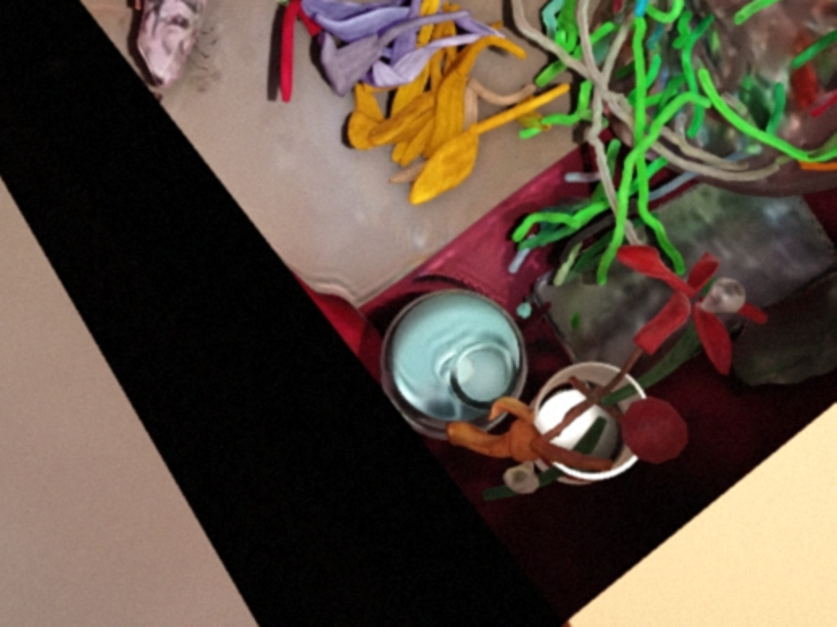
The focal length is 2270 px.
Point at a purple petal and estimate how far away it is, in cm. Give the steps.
Pixel: (383, 74)
Opposite edges: (374, 79), (485, 25)
Size in pixels = √((485 − 374)² + (79 − 25)²) = 123 px
Actual size ≈ 7.0 cm
Depth = focal length × actual size ÷ size in pixels = 2270 × 7.0 ÷ 123 = 129.2 cm
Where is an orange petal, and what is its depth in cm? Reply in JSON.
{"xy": [445, 102], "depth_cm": 129.0}
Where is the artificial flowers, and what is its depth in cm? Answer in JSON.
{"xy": [660, 439], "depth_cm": 107.3}
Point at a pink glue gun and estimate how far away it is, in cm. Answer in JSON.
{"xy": [163, 47], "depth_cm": 129.6}
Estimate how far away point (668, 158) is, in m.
1.256
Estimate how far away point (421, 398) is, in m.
1.197
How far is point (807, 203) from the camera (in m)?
1.303
